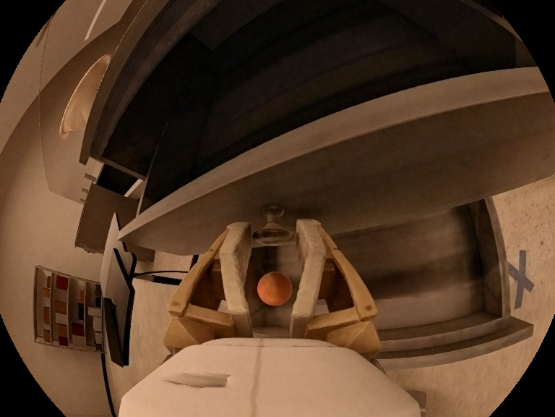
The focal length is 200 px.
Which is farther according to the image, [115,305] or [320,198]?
[115,305]

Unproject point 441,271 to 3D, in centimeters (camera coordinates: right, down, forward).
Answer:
(30.6, 11.7, 28.3)

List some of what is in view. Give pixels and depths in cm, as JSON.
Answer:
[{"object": "orange", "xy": [269, 284], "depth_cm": 41.0}]

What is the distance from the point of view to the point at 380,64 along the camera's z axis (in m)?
0.207

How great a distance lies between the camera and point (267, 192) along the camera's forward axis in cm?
12.7

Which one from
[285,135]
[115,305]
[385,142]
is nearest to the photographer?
[385,142]

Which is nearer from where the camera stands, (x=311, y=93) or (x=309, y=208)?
(x=309, y=208)

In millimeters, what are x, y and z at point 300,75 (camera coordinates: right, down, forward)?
(40, -224, 295)

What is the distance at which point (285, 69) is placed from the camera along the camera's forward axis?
329mm

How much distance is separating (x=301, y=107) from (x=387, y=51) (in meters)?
0.163

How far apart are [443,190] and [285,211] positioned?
126 millimetres

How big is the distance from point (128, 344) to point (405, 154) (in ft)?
2.148

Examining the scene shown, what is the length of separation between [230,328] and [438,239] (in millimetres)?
403

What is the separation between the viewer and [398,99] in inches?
2.74

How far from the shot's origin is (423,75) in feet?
0.544

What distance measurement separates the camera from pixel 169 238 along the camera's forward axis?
0.794ft

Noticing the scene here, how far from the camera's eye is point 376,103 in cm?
7.6

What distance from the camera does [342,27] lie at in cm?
28.3
